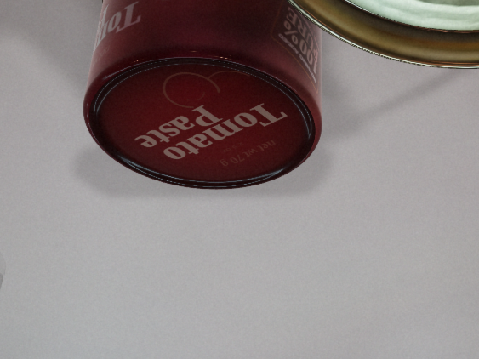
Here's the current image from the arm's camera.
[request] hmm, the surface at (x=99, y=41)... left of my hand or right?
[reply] left
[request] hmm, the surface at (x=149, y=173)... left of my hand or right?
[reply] left
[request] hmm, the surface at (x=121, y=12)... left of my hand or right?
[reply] left
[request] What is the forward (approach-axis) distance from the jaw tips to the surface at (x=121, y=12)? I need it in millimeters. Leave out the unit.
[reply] 53
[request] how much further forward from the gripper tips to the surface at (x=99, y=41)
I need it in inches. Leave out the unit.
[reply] 2.0
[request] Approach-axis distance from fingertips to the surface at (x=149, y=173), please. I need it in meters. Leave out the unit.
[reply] 0.047
